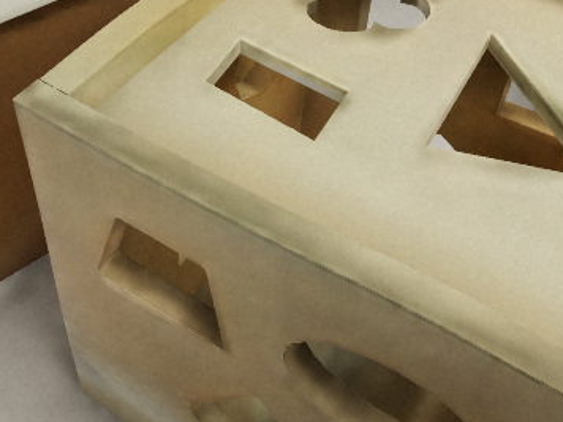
Input: From the camera's point of view, is pixel (473, 367) more than 10 inches away? Yes or no?
Output: No
Input: What's the z-distance of the wooden shape sorter box located at (139, 245) from the camera, in inches?
Output: 10 inches
Input: Distance of pixel (78, 116) from the lens, in inches?
Output: 7 inches
Input: I'd like the distance from the camera to pixel (506, 364). [inches]
Output: 5 inches
Input: Say the depth of pixel (374, 339). [inches]
Output: 6 inches
Input: pixel (64, 114) further than 10 inches from cam
Yes or no?
Output: No
Input: Guess how far pixel (130, 13) is from the lens. [inches]
Output: 8 inches
Input: what is distance of pixel (269, 166) to the camera
[inches]
Output: 7 inches
